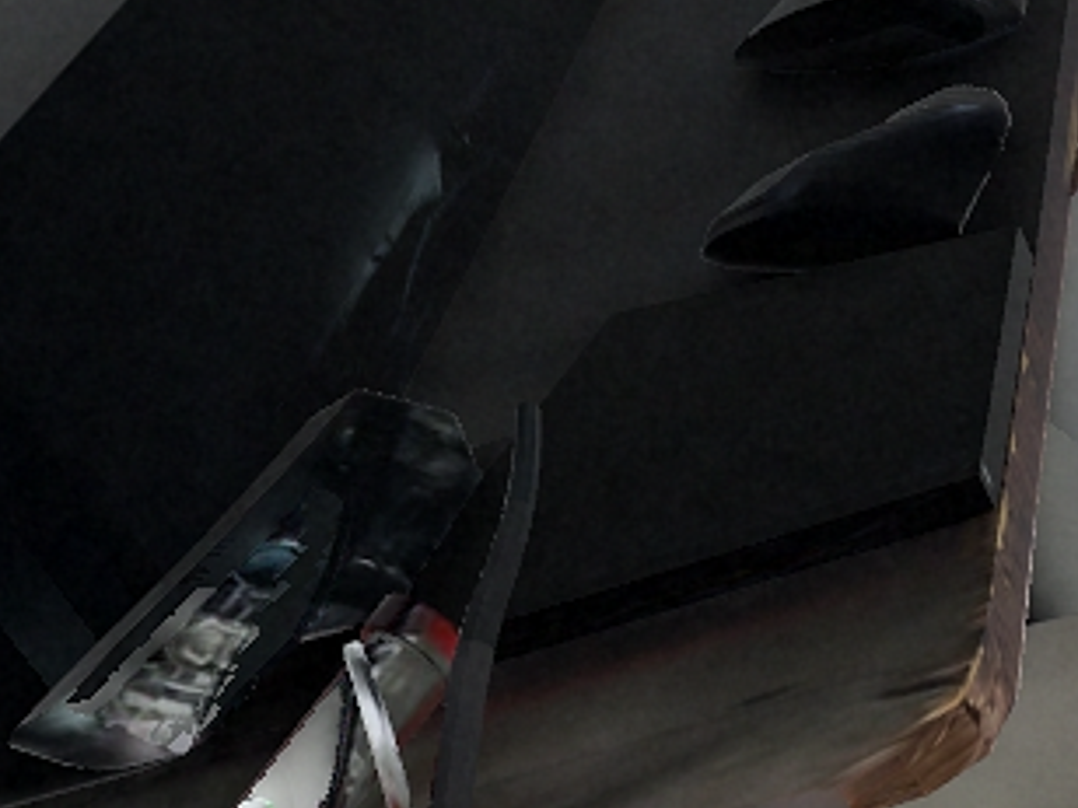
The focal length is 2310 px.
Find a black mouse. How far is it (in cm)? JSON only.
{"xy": [901, 180], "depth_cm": 57.4}
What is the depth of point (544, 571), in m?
0.512
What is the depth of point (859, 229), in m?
0.565
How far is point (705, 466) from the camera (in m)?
0.518
